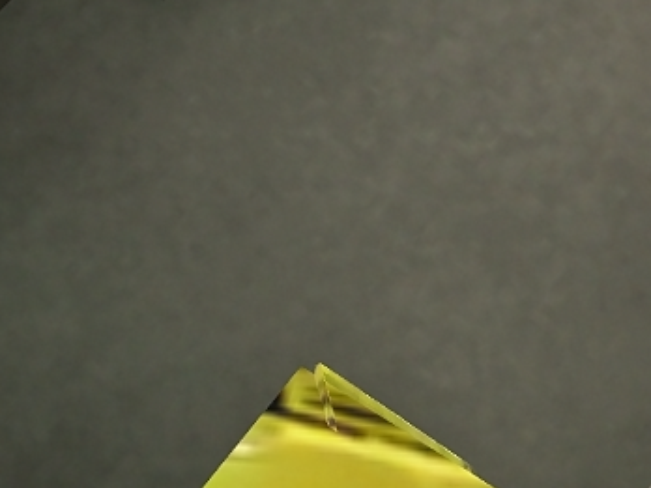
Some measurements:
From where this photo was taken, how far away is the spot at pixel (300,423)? about 16.0 cm
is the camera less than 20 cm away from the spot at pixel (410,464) yep
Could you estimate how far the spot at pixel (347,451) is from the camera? about 15.2 cm
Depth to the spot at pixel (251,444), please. about 15.3 cm
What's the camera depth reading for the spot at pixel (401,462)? about 14.9 cm
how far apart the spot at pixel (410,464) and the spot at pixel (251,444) about 2.1 cm
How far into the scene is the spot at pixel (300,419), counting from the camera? about 16.1 cm
